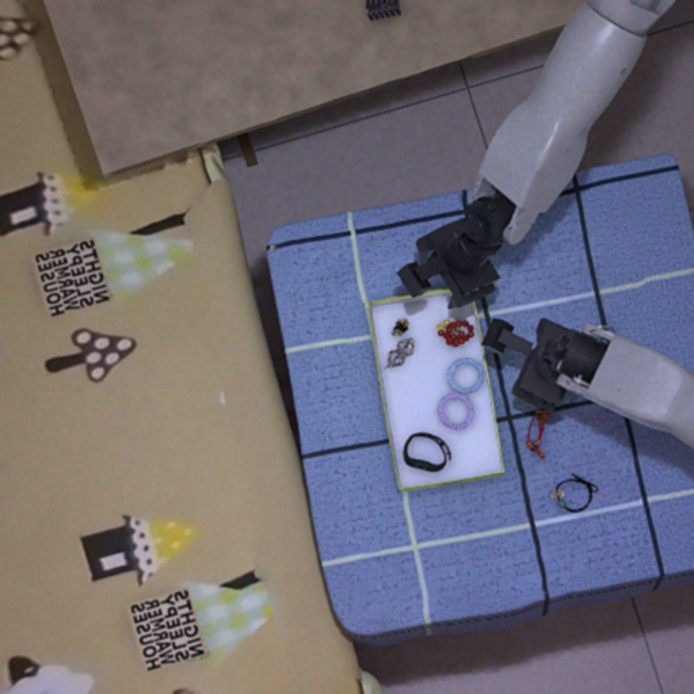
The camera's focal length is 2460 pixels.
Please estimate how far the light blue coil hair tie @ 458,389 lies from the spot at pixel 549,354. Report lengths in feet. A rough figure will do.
around 1ft
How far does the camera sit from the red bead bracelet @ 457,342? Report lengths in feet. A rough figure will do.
around 12ft
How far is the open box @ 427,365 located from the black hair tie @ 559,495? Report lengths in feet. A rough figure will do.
around 1ft
